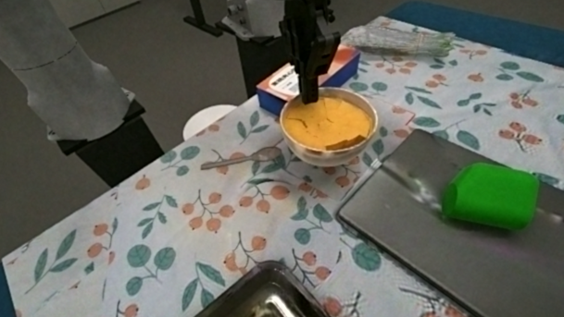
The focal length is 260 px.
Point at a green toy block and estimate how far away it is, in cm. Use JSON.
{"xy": [503, 200], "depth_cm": 27.7}
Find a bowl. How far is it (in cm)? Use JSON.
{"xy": [307, 153], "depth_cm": 30.1}
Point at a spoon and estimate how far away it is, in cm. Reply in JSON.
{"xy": [268, 152], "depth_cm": 42.8}
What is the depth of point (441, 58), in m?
0.535
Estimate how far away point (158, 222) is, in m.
0.374
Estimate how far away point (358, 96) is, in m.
0.336
